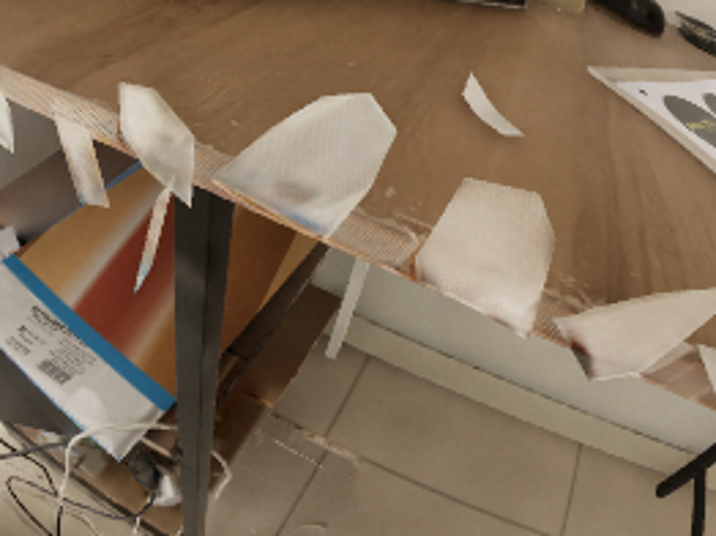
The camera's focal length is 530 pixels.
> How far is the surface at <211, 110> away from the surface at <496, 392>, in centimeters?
92.4
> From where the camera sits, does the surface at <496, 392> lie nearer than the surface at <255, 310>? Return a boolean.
false
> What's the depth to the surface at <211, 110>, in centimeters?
16.6
